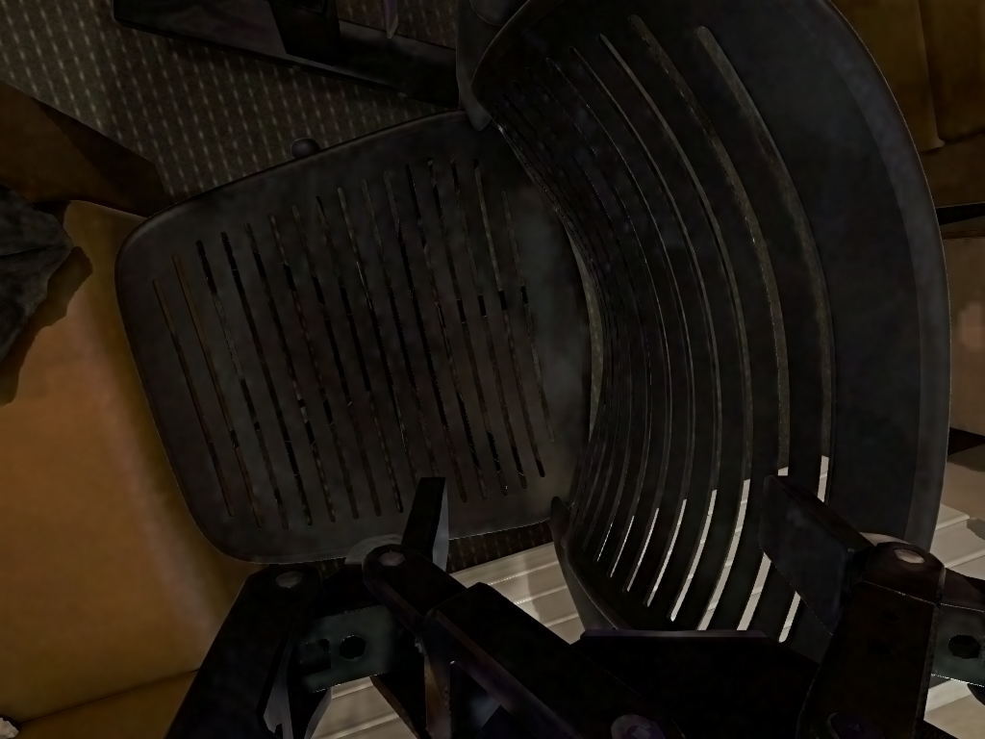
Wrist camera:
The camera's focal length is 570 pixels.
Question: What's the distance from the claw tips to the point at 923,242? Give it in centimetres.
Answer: I'd put it at 22.0 centimetres.

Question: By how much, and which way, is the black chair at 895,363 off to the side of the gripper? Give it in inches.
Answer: Close to 7.0 inches to the right.

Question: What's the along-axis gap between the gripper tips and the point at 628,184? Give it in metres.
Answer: 0.263 metres ahead.

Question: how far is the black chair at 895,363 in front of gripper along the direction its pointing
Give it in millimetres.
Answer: 131 millimetres in the pointing direction.

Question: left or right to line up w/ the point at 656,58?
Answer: The answer is right.

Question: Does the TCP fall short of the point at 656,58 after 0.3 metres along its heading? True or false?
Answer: False

